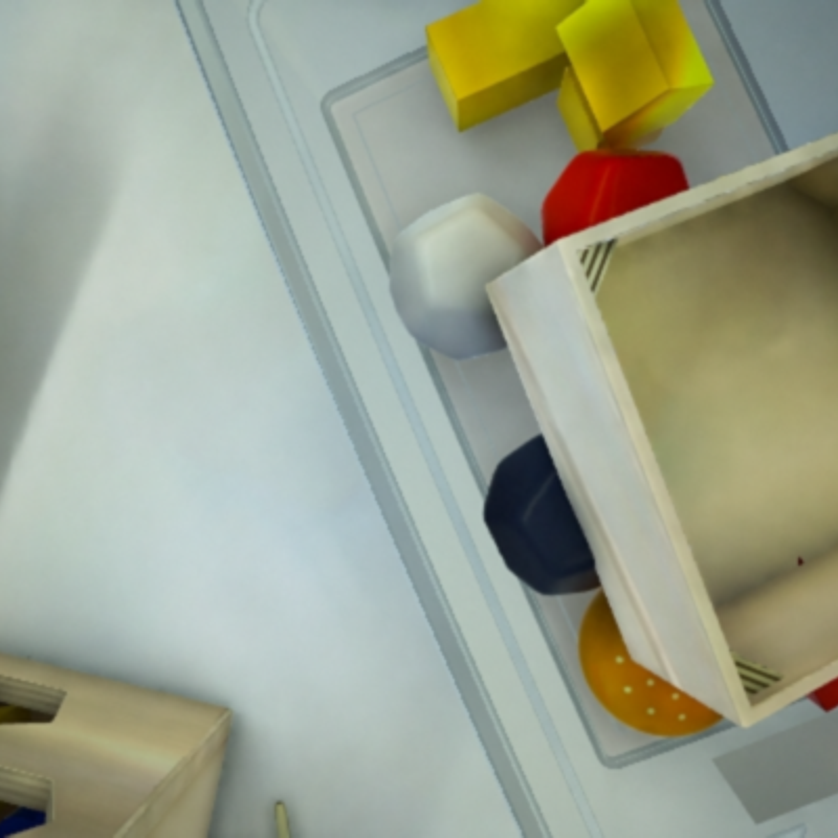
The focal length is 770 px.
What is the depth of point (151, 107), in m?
0.312
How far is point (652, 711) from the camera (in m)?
0.269
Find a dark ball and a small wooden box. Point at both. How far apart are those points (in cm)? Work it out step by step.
Dark ball: pixel (539, 510), depth ≈ 24.7 cm
Small wooden box: pixel (828, 434), depth ≈ 26.4 cm
Difference in the image plane ≈ 10.4 cm
Depth difference = 26.4 - 24.7 = 1.7 cm
Straight-line distance = sqrt(difference in the image plane^2 + depth difference^2) = sqrt(10.4^2 + 1.7^2) = 10.5 cm
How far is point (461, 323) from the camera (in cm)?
25.7
